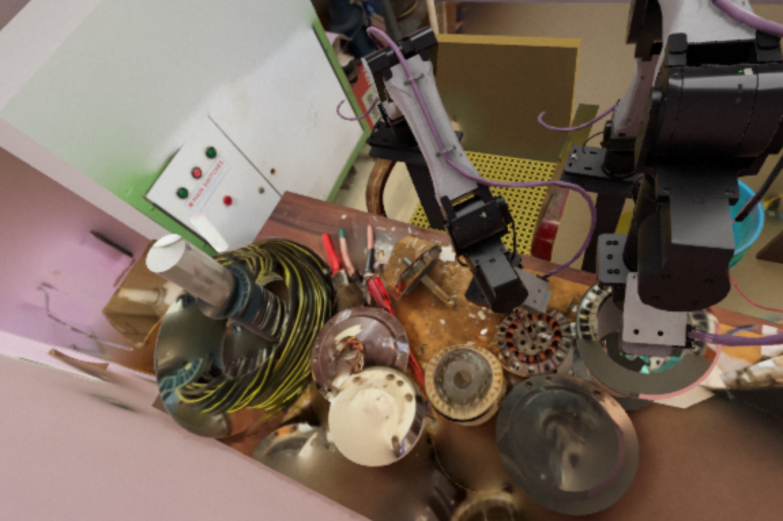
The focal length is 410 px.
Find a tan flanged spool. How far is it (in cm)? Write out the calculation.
Position in the image: (463, 367)
Endpoints: (452, 421), (477, 347)
Size in the image = √((477 - 452)² + (421 - 347)²) = 78 px
True size ≈ 12.4 cm
Distance = focal length × true size / size in the image = 410 × 12.4 / 78 = 65.2 cm
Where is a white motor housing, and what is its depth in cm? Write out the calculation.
Position in the image: (361, 407)
Endpoints: (354, 462), (400, 370)
Size in the image = √((400 - 354)² + (462 - 370)²) = 103 px
True size ≈ 16.0 cm
Distance = focal length × true size / size in the image = 410 × 16.0 / 103 = 63.7 cm
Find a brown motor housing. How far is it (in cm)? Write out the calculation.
Position in the image: (346, 331)
Endpoints: (310, 366), (404, 329)
Size in the image = √((404 - 310)² + (366 - 329)²) = 101 px
True size ≈ 18.9 cm
Distance = focal length × true size / size in the image = 410 × 18.9 / 101 = 76.7 cm
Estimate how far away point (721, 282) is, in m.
0.276
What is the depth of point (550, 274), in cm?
64.5
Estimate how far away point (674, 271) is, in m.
0.279
